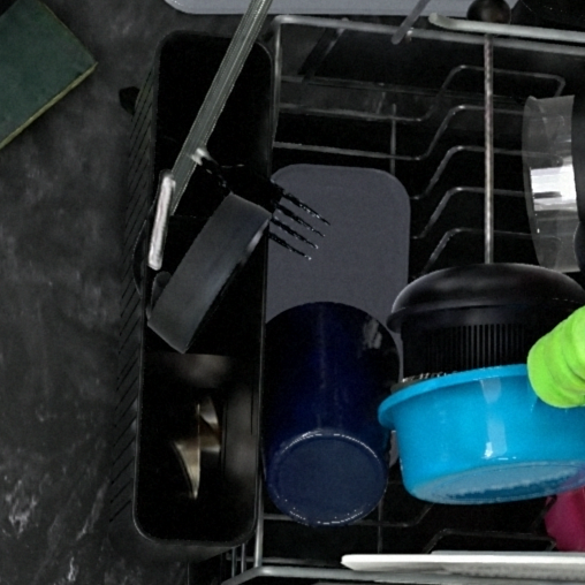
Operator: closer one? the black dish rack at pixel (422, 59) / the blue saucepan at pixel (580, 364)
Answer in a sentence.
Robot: The blue saucepan is closer to the camera.
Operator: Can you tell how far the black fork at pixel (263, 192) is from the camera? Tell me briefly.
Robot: Estimated at 103.1 centimetres.
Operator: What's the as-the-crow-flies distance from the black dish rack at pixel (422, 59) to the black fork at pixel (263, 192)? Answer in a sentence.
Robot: The distance is about 14.2 centimetres.
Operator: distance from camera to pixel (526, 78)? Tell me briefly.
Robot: 114.0 centimetres or so.
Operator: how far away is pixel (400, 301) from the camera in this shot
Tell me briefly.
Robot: 102.8 centimetres.
